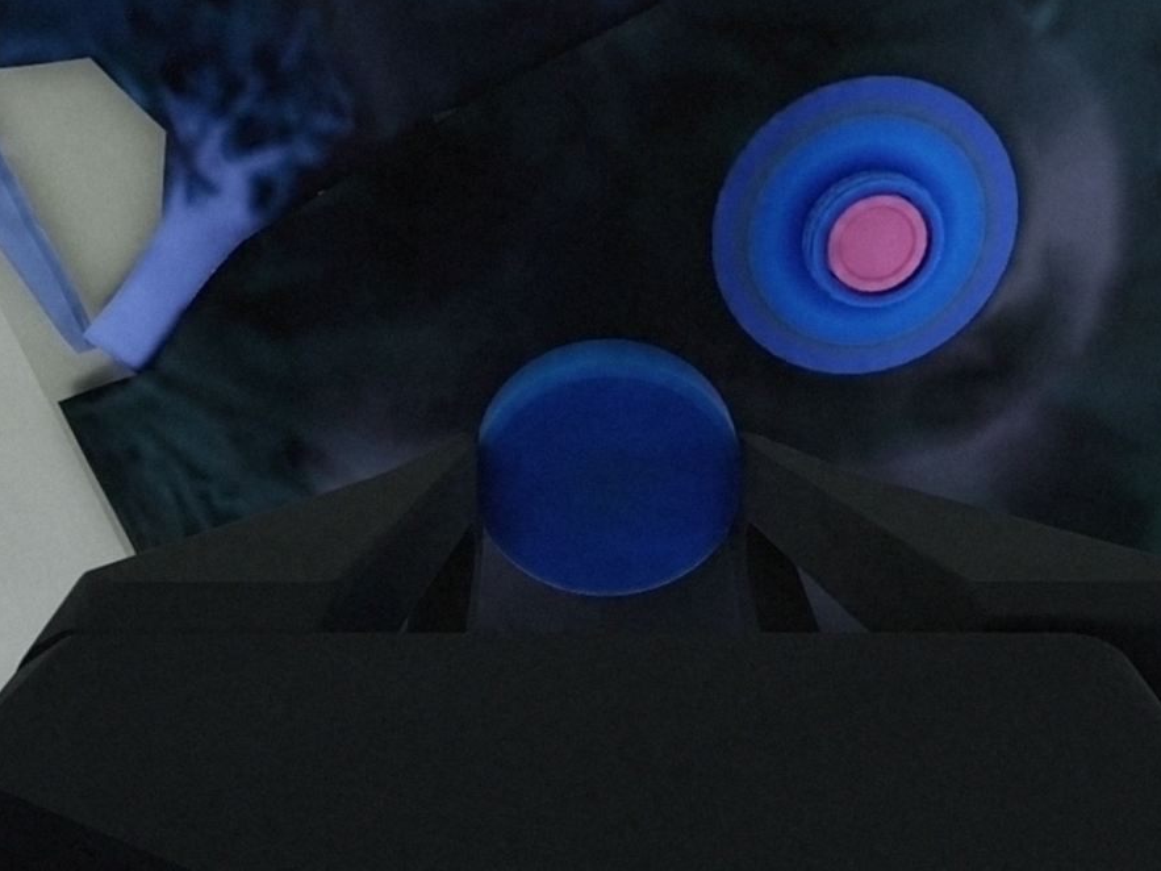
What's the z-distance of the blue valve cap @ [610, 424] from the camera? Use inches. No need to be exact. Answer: 5 inches
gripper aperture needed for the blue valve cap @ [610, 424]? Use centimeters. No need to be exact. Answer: 3 centimeters
